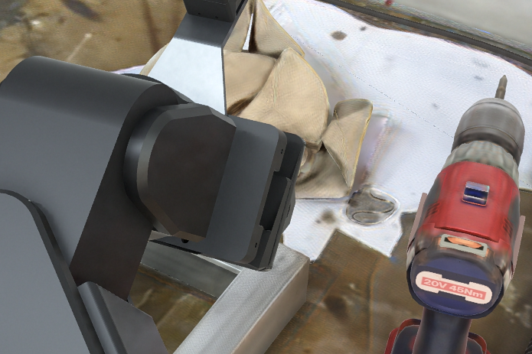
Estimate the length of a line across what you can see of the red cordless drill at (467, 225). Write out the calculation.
Actual span ≈ 6.3 cm
Opposite edges: (415, 214), (521, 238)
Apparent span = √((521 − 415)² + (238 − 214)²) = 109 px
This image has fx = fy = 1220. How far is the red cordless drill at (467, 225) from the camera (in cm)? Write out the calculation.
Depth = focal length × actual span ÷ apparent span = 1220 × 6.3 ÷ 109 = 70.5 cm
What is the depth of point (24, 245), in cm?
44.2
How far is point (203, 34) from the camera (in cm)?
57.3
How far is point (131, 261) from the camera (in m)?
0.495
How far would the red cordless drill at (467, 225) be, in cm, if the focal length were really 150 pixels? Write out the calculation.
Depth = focal length × actual span ÷ apparent span = 150 × 6.3 ÷ 109 = 8.7 cm
